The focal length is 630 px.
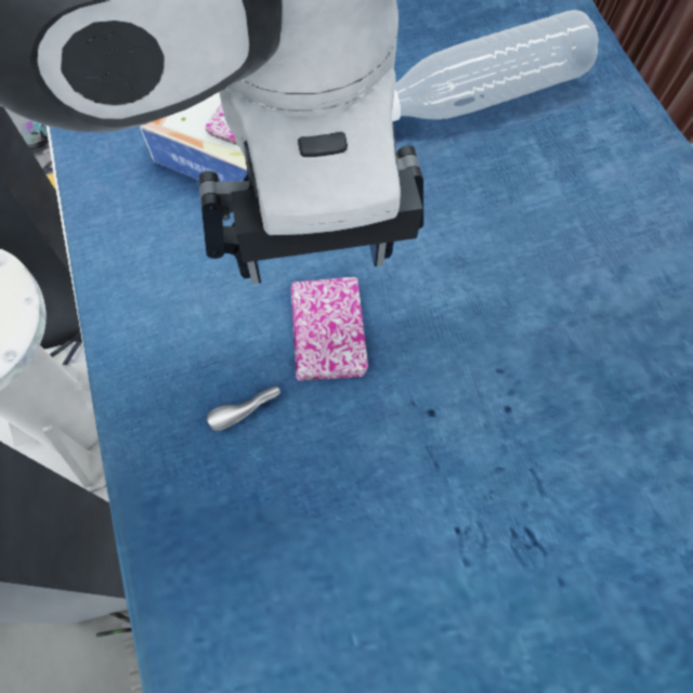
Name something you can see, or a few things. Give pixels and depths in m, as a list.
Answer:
- small metallic utensil (219, 414): 0.505 m
- clear plastic bottle (521, 54): 0.598 m

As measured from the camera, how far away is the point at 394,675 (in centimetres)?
43.8

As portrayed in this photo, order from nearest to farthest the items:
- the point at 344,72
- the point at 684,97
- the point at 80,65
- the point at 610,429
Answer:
the point at 80,65, the point at 344,72, the point at 610,429, the point at 684,97

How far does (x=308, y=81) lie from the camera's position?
268 millimetres

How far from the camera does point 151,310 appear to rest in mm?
546

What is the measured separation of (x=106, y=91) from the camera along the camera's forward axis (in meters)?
0.215

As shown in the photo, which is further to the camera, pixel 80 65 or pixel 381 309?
pixel 381 309

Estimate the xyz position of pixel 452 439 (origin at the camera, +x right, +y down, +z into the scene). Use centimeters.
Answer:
(8.4, 7.4, 50.6)

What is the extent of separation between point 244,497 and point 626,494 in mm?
295

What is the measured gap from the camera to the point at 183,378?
52.1 centimetres

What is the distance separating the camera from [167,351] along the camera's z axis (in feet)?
1.741

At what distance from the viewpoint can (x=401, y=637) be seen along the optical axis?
447 mm

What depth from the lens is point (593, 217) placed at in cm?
59.7

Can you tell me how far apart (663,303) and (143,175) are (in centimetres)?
49.1

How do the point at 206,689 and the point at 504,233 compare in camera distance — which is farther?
the point at 504,233

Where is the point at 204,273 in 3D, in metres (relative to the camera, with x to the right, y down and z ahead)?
(-0.126, -0.065, 0.562)

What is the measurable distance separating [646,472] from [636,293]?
0.161 metres

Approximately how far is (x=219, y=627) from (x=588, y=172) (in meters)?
0.520
